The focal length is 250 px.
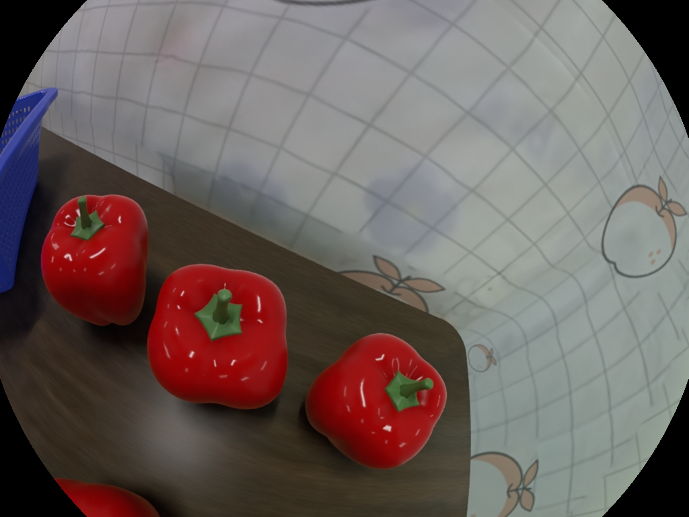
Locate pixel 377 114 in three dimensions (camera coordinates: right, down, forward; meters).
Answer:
(0.033, -0.146, 0.224)

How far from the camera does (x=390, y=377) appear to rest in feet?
0.402

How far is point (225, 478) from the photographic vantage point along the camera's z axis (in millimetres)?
109

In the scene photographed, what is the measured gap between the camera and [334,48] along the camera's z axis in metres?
0.180

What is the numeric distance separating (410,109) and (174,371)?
0.274m

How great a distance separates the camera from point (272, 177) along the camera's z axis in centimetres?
28.8

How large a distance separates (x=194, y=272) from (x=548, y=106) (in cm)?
34.5

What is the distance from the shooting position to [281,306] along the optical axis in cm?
12.3

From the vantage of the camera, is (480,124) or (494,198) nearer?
(480,124)

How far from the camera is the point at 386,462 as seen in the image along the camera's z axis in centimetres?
9.6

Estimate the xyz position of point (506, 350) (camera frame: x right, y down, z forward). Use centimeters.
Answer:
(32.5, 18.3, 40.6)

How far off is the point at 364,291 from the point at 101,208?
25.3 cm

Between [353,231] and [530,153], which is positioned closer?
[530,153]

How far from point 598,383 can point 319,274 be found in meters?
0.451

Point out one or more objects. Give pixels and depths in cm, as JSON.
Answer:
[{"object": "red pepper", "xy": [109, 228], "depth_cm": 9.5}]

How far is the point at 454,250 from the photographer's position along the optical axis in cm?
31.9

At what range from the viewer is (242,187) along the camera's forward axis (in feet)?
0.989
